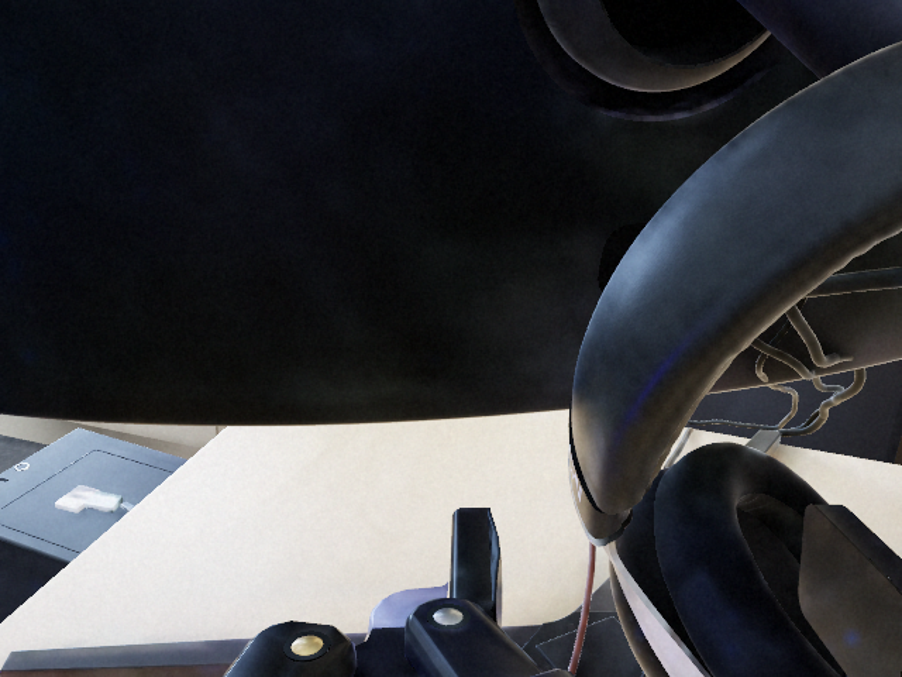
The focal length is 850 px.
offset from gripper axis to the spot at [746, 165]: Right 2.3 centimetres, up 7.1 centimetres
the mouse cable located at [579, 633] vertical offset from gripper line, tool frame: Down 15.6 centimetres
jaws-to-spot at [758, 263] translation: Right 2.1 centimetres, up 5.3 centimetres, forward 0.7 centimetres
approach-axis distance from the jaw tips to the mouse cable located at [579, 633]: 22.6 centimetres
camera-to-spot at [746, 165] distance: 17.4 centimetres
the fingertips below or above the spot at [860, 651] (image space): Above
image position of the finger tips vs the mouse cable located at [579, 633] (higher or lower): Higher
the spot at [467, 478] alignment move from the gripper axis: Left 3.2 centimetres, down 14.6 centimetres
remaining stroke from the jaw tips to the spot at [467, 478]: 40.2 centimetres
